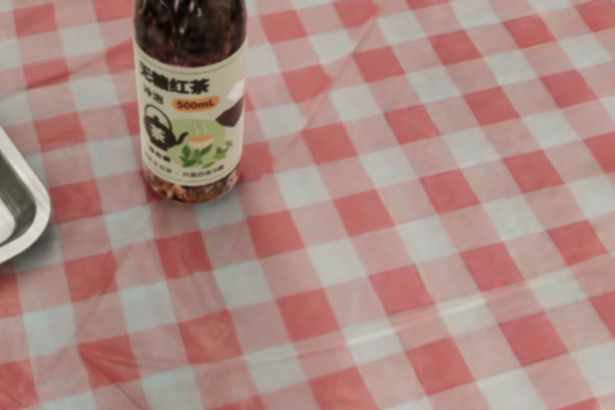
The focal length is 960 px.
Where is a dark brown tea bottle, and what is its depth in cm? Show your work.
Location: (204, 163)
Edge pixels: (138, 101), (244, 101)
Apparent size = 244 - 138 = 106 px
Actual size ≈ 6.3 cm
Distance from the camera = focal length × actual size / apparent size = 960 × 6.3 / 106 = 57.1 cm
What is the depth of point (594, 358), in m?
0.560
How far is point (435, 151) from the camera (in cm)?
65.3
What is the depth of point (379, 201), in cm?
62.8
